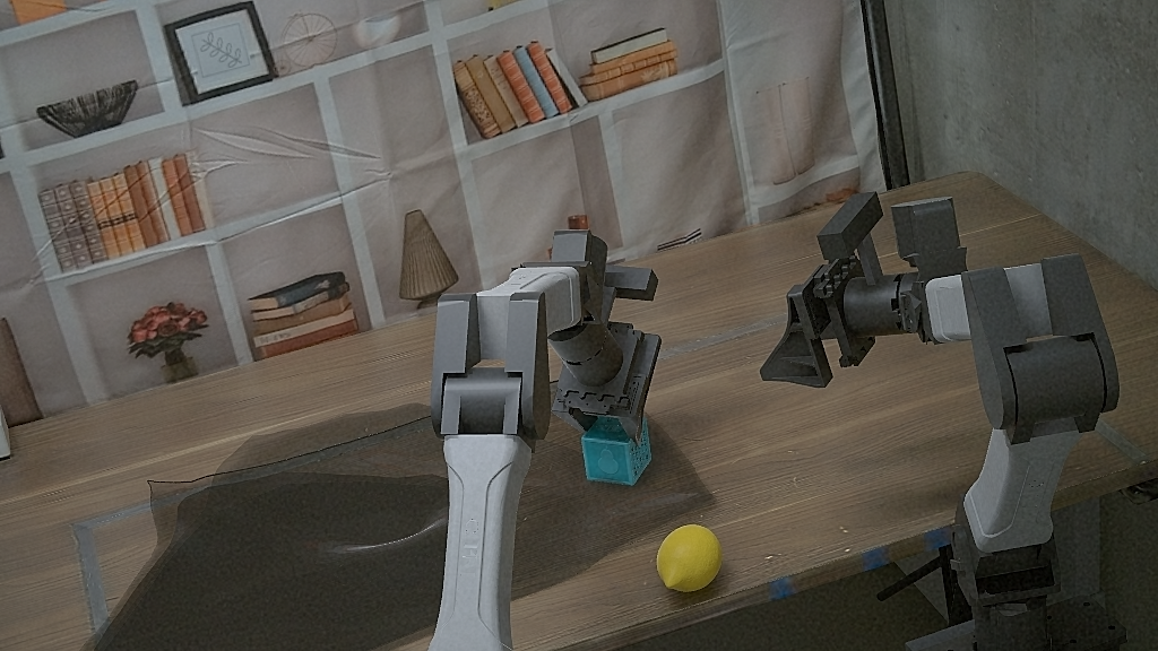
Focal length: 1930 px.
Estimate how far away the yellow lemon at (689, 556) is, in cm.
187.2
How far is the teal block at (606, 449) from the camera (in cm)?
215.7
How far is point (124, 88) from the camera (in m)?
2.200
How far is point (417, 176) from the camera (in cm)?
238.6
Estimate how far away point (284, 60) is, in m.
2.260
